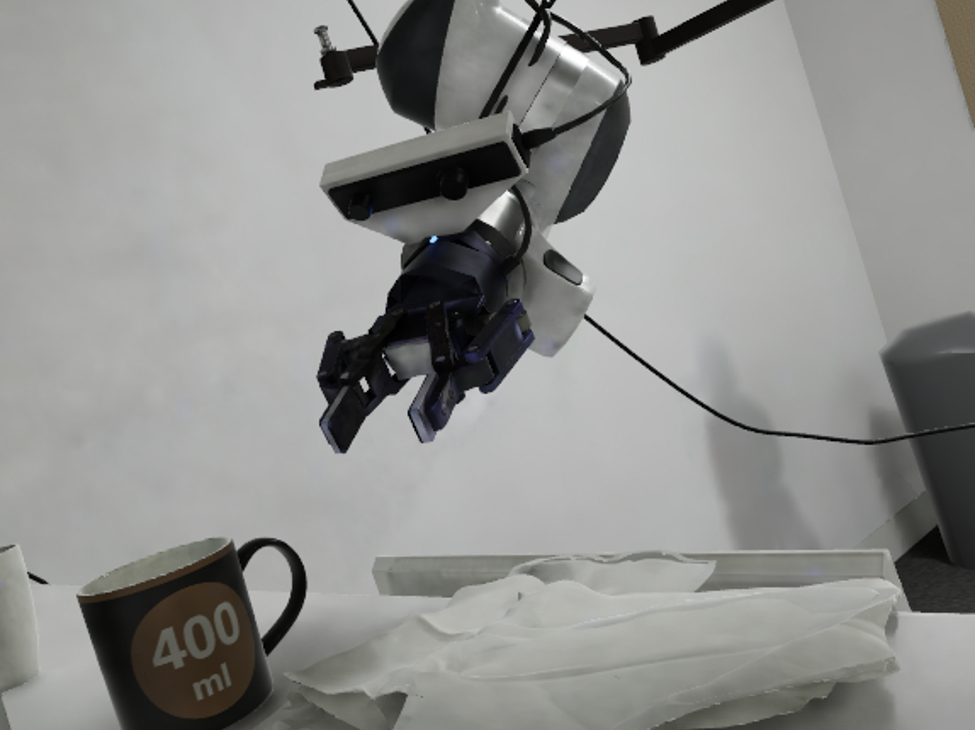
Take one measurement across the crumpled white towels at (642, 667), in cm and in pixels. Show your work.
True size: about 19.8 cm
Edges: (399, 715), (888, 619)
Apparent size = sqrt((888 - 399)^2 + (715 - 619)^2) = 498 px
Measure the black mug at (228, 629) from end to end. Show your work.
True size: about 12.3 cm
Edges: (101, 672), (303, 604)
Apparent size = sqrt((303 - 101)^2 + (672 - 604)^2) = 213 px
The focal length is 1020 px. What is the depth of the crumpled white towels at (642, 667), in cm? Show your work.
Depth = focal length * true size / apparent size = 1020 * 19.8 / 498 = 40.6 cm
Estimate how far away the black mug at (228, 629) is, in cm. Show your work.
Depth = focal length * true size / apparent size = 1020 * 12.3 / 213 = 58.9 cm
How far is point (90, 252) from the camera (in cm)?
162.9
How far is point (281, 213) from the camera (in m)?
1.871
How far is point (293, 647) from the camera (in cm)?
66.7
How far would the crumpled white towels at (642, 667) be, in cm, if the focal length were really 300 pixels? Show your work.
Depth = focal length * true size / apparent size = 300 * 19.8 / 498 = 11.9 cm
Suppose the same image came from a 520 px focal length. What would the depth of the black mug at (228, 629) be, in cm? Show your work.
Depth = focal length * true size / apparent size = 520 * 12.3 / 213 = 30.0 cm
